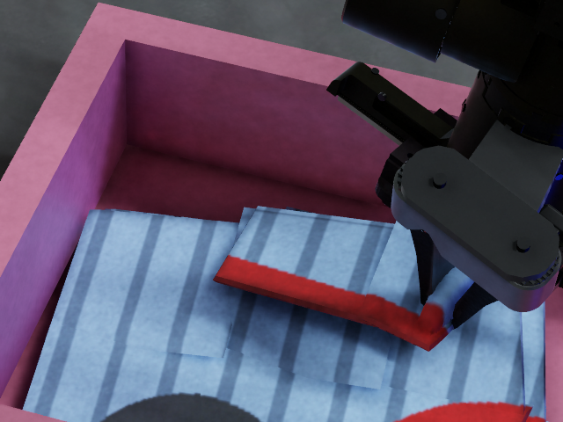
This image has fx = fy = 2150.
the point at column 395, row 385 depth from viewpoint: 98.7 cm
distance camera to the point at column 61, row 201: 101.9 cm
the point at column 494, row 236 vs the point at column 140, row 169 farther: the point at column 140, row 169
the point at column 408, row 257 ↔ the point at column 470, row 148 distance: 13.3 cm
the point at column 140, row 169 distance from the point at column 61, row 201: 9.2 cm
camera depth of the point at column 470, row 148: 88.1 cm
the point at column 296, row 166 camera depth: 109.1 cm
the point at column 408, row 257 depth value: 100.4 cm
